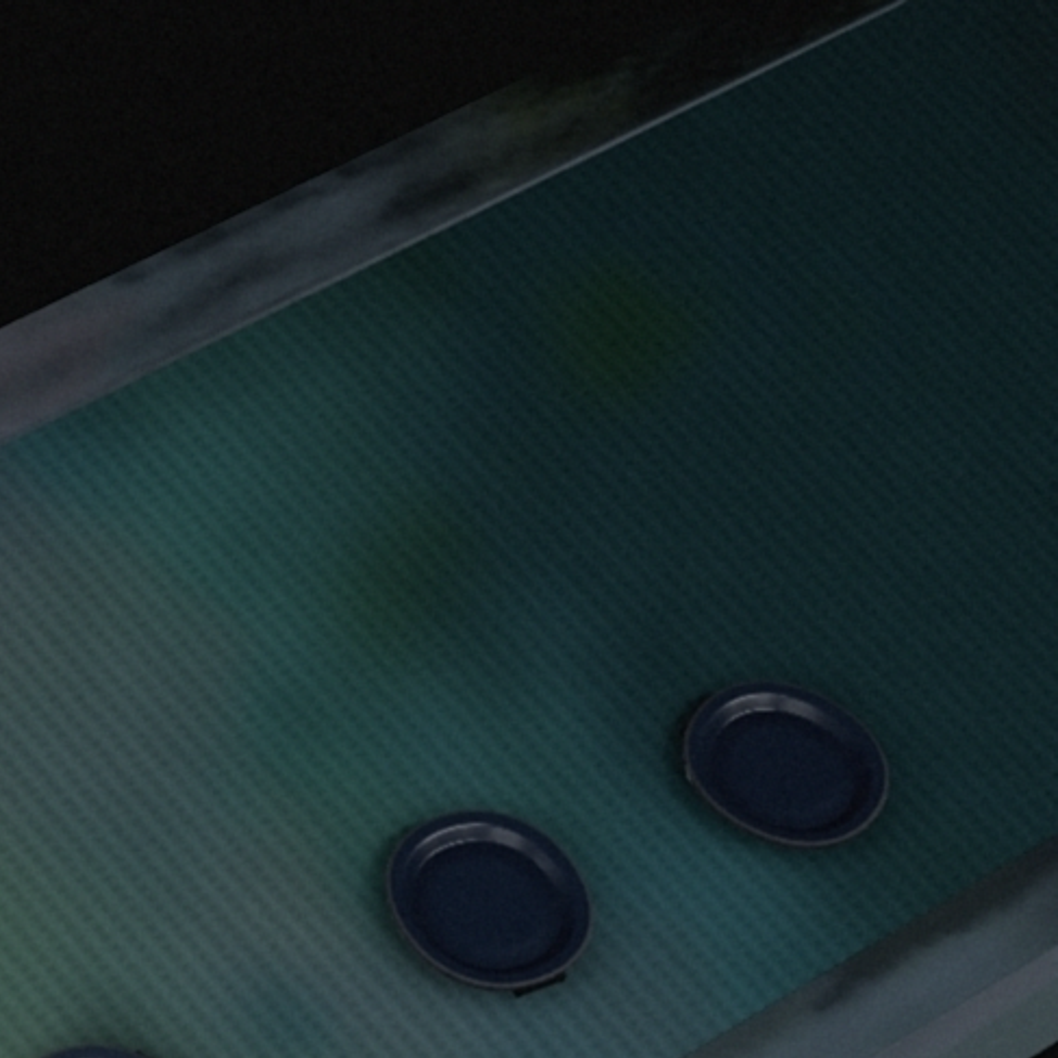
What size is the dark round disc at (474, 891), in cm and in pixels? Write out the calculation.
Actual size ~ 6.8 cm
Opposite edges: (399, 841), (577, 959)
Apparent size = sqrt((577 - 399)**2 + (959 - 841)**2) = 214 px
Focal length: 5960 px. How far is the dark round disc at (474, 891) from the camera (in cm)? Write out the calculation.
Depth = focal length * actual size / apparent size = 5960 * 6.8 / 214 = 189.4 cm
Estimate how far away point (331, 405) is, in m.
2.00
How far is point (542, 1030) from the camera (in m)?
1.86
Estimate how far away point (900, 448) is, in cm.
203.2
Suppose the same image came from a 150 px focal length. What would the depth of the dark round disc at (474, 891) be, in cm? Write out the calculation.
Depth = focal length * actual size / apparent size = 150 * 6.8 / 214 = 4.8 cm
